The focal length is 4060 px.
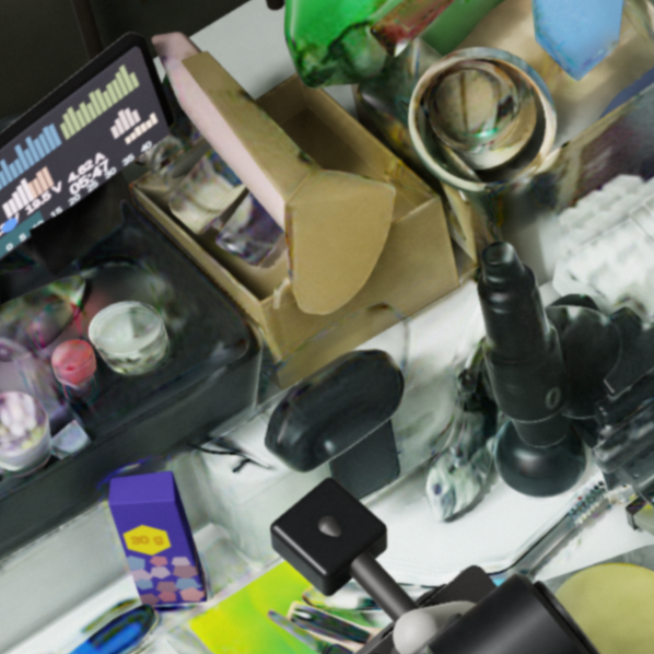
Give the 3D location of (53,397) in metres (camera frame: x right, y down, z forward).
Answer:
(-0.146, 0.038, 2.162)

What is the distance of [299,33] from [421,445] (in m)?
0.235

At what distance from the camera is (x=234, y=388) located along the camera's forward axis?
84.91 inches

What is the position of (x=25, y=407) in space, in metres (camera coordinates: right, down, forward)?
(-0.156, 0.042, 2.109)

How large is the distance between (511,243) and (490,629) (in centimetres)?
45.0

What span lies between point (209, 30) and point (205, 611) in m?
0.403

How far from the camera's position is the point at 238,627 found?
2159 millimetres

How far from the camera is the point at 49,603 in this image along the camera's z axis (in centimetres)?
218.6

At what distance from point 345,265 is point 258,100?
0.511ft

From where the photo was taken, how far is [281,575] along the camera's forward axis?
217.8 cm

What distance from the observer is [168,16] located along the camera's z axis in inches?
93.87

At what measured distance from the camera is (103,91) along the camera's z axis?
2.193 m

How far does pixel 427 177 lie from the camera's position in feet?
7.290

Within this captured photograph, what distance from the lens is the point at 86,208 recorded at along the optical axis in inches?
87.70
